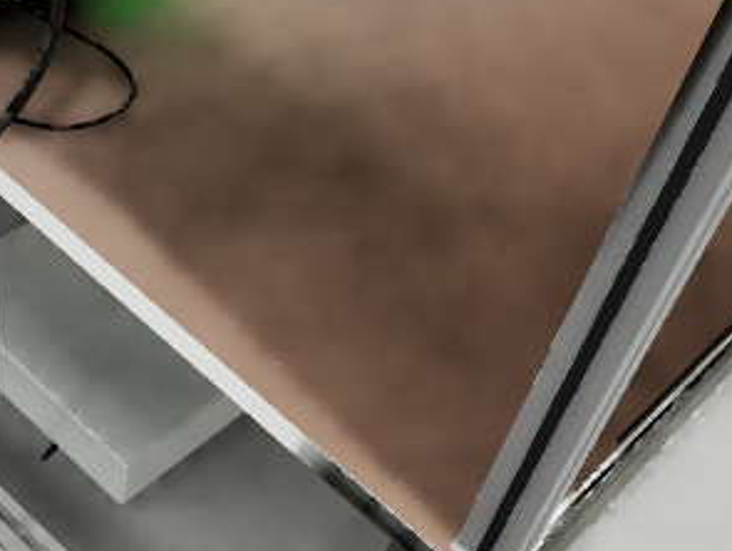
If I'm looking through this camera, how far away is point (452, 83)?
126.8 cm

Calculate the distance from point (452, 83) to point (142, 16).
27.5 cm

Distance from camera: which is greater, point (723, 179) or point (142, 16)?
point (142, 16)

